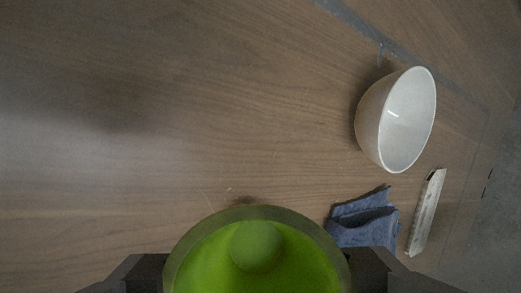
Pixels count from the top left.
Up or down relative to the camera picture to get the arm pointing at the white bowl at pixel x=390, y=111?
That's a move up.
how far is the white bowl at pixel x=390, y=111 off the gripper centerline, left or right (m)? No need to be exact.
It's 0.20 m to the right.
